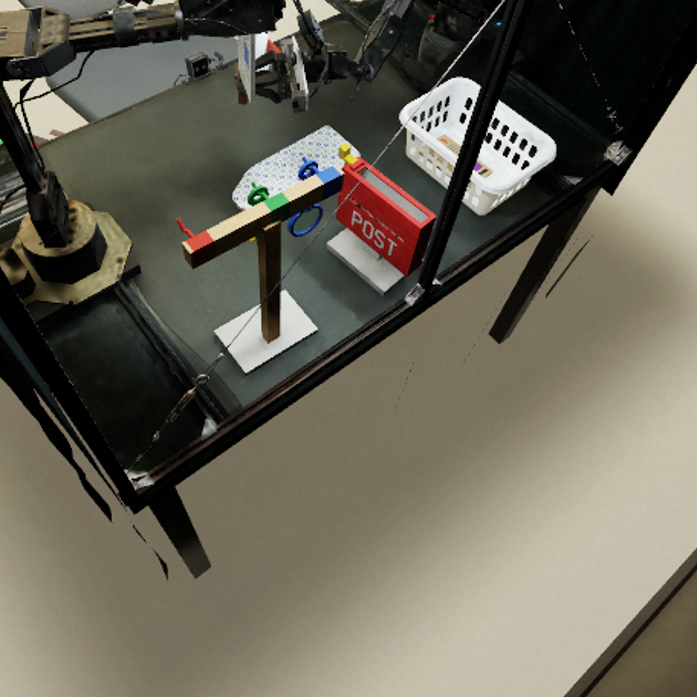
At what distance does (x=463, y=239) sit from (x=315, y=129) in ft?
1.347

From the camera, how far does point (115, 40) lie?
2.522 ft

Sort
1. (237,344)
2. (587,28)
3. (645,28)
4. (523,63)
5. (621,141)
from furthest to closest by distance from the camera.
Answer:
(523,63)
(621,141)
(587,28)
(645,28)
(237,344)

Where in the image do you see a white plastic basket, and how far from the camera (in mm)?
[480, 202], 1267 mm

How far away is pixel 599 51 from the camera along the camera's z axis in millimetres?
1317

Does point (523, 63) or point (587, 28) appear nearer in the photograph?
point (587, 28)

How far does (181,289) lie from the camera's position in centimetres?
116.2

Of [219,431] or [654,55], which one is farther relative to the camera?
[654,55]

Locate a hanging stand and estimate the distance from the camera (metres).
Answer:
[272,333], 1.095 metres

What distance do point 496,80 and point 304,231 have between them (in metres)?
0.378

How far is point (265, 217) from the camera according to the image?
0.829 meters

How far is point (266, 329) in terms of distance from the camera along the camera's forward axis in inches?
42.28

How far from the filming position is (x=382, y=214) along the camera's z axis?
109.7 cm

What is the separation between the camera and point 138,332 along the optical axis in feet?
3.656

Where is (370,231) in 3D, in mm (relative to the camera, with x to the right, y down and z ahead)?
(37, -211, 1157)

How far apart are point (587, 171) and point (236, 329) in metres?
0.834

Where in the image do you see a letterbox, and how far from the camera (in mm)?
(385, 219), 1099 mm

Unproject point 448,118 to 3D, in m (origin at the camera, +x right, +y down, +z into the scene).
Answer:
(0.214, -0.501, 1.401)

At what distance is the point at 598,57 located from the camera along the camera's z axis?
1327mm

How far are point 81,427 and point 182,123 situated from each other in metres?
0.864
